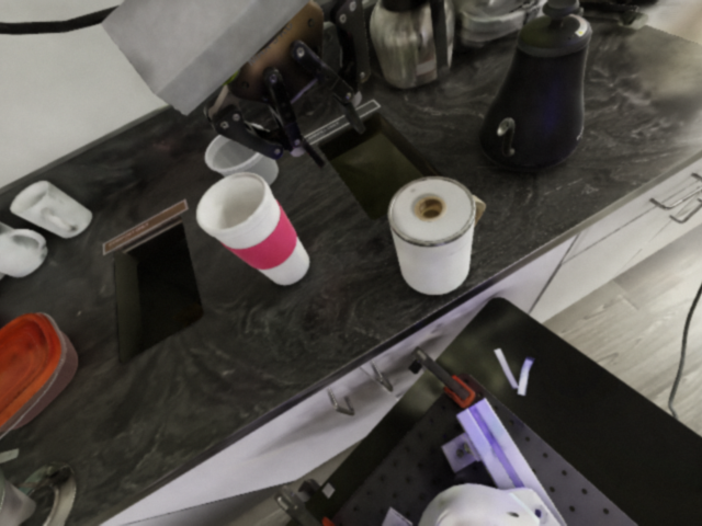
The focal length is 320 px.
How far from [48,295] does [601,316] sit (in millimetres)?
1567

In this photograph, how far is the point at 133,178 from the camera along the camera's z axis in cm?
72.5

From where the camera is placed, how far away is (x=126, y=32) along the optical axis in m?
0.125

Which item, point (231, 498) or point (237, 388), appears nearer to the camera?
point (237, 388)

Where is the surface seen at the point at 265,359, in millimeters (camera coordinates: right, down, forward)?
(-114, 133, 440)

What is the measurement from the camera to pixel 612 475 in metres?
0.372

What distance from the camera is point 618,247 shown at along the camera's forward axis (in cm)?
70.6

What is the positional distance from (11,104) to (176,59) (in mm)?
709

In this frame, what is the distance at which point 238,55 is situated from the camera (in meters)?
0.133

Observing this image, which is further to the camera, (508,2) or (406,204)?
(508,2)

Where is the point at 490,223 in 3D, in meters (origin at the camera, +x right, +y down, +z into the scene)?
(0.207, -0.059, 0.451)

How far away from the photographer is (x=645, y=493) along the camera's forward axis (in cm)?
35.5

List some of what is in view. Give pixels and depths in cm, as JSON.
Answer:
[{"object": "white mug", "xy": [10, 252], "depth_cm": 62.3}, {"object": "silver coffee pot", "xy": [399, 38], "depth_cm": 56.5}, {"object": "cabinet door", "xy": [588, 273], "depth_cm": 77.7}, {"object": "white travel cup", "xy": [267, 235], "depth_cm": 38.2}, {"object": "black gooseneck kettle", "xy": [531, 122], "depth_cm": 41.8}, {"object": "white canister", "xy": [434, 264], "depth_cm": 34.5}]

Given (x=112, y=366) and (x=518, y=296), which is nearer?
(x=112, y=366)

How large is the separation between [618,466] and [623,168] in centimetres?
40.3

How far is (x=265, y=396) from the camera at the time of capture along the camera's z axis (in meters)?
0.415

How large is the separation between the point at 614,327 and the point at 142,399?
139.0cm

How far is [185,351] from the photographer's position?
48.1 cm
